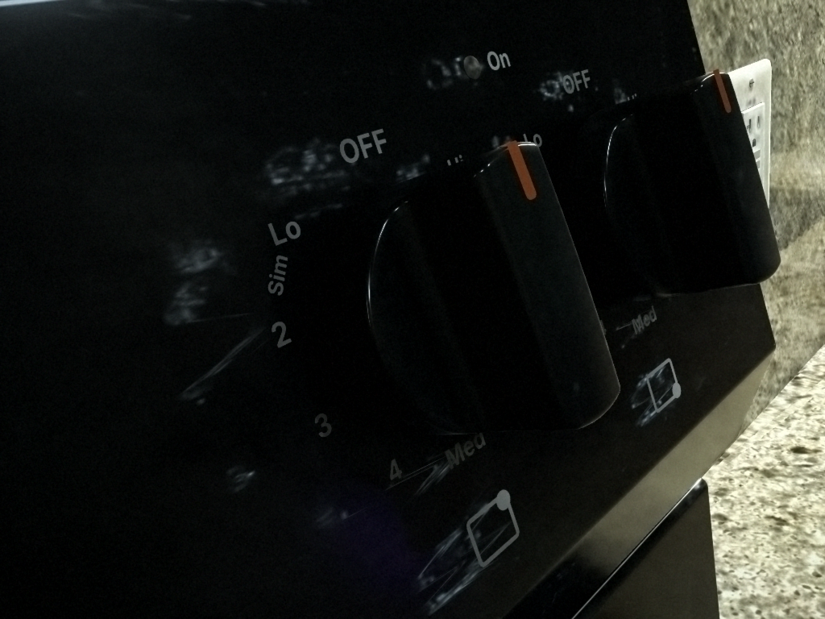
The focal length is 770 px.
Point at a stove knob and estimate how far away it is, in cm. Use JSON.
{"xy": [413, 330], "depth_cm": 13.2}
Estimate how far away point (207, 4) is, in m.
0.130
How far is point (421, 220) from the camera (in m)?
0.131
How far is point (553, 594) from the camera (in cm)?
18.7
